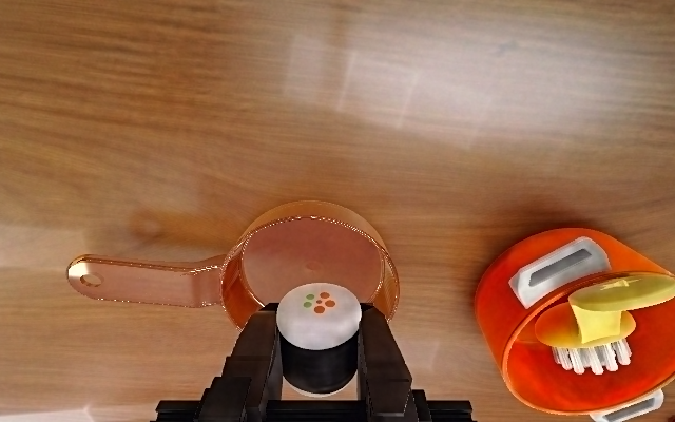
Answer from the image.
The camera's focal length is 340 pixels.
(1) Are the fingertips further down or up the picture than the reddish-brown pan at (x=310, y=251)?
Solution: In the picture, the fingertips appear further down.
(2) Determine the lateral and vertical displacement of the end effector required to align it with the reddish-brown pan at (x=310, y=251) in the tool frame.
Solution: 0.6 centimeters left and 1.5 centimeters up, then it's aligned.
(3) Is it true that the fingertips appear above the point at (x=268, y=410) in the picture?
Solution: Yes.
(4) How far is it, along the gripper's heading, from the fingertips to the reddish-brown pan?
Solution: I'd say 3.5 centimeters.
